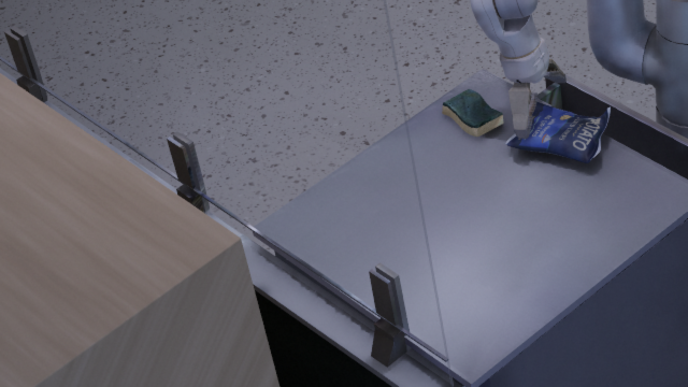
Tell me the distance from the viewpoint to point (165, 299). Round it. Answer: 208 centimeters
Camera distance of the chip bag at (555, 127)? Round it. Answer: 336 centimeters
Quick one: depth of point (368, 347)? Round it. Answer: 313 centimeters
Where along the depth axis is point (182, 342), counting from the camera? Round it. Answer: 214 centimeters
In this picture, how far from the camera is point (475, 232)? Round it. Answer: 324 centimeters
how far between the chip bag at (555, 127) and point (435, 383)
Round it. Answer: 62 centimeters
How far are point (483, 374) and point (182, 342) from each other? Round it. Answer: 96 centimeters
the depth at point (483, 374)? Round it. Answer: 297 centimeters
